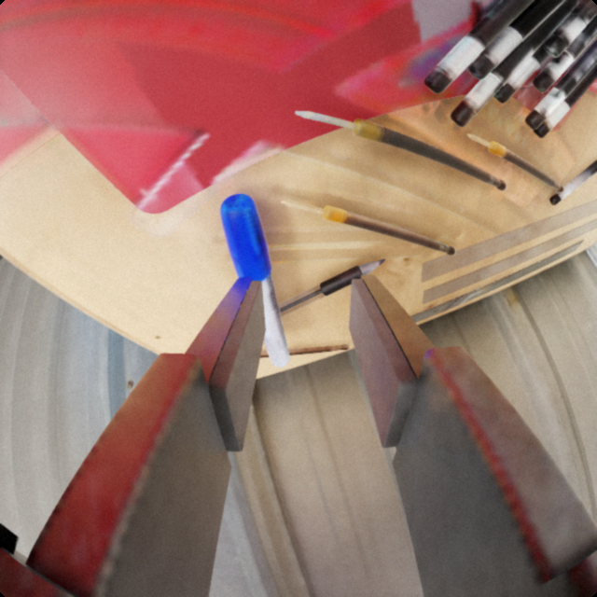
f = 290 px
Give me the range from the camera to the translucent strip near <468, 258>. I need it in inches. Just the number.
7

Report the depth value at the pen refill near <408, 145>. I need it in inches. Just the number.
3

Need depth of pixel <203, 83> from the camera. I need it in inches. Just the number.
2

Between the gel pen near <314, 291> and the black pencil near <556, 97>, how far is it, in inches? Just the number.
6

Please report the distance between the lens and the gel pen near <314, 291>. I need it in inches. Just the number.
6

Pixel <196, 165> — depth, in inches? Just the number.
3

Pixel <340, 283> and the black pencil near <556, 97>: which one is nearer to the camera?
black pencil near <556, 97>

